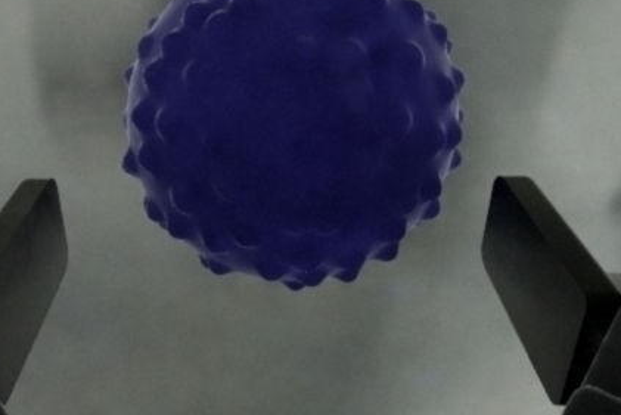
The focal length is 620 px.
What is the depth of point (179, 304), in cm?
24.3
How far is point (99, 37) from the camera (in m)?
0.193
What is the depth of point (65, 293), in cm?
24.1
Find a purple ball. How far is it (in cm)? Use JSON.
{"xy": [300, 111], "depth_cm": 11.7}
